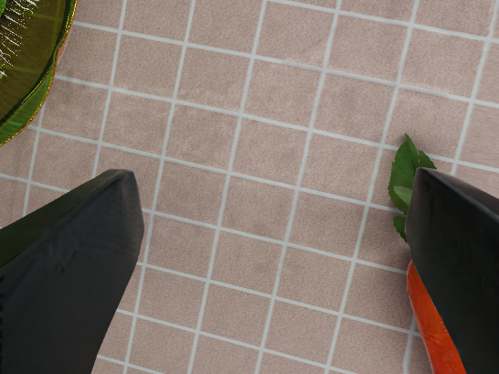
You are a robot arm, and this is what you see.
| fingertip proximity the point at [495, 118] or the point at [299, 260] | the point at [299, 260] |
| the point at [272, 308] along-axis offset from the jaw tips | 10.2 centimetres |
| Hand cam up/down from the tool axis for the point at [272, 308] | down |
